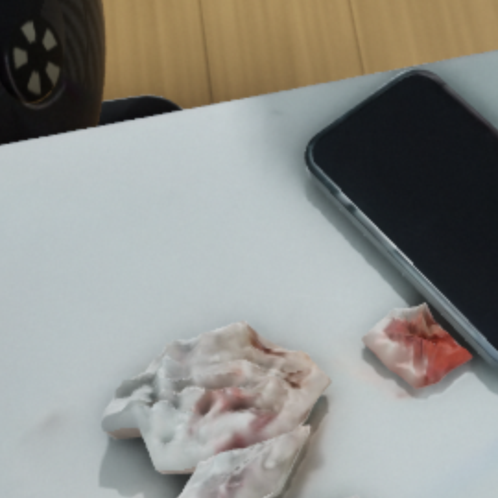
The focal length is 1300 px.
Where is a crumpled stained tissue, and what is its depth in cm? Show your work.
Pixel: (235, 438)
Edges: (161, 472), (301, 350)
Span in the image = sqrt((301 - 161)^2 + (472 - 350)^2) = 186 px
Actual span ≈ 7.7 cm
Distance from the camera = focal length * actual span / span in the image = 1300 * 7.7 / 186 = 53.8 cm
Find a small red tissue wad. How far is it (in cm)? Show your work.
Pixel: (410, 329)
Edges: (387, 314), (443, 378)
Span in the image = sqrt((443 - 387)^2 + (378 - 314)^2) = 85 px
Actual span ≈ 3.6 cm
Distance from the camera = focal length * actual span / span in the image = 1300 * 3.6 / 85 = 55.1 cm
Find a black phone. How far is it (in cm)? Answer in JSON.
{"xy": [463, 192], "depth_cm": 58.0}
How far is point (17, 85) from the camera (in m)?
1.15
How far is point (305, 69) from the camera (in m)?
1.61
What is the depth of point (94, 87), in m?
1.30
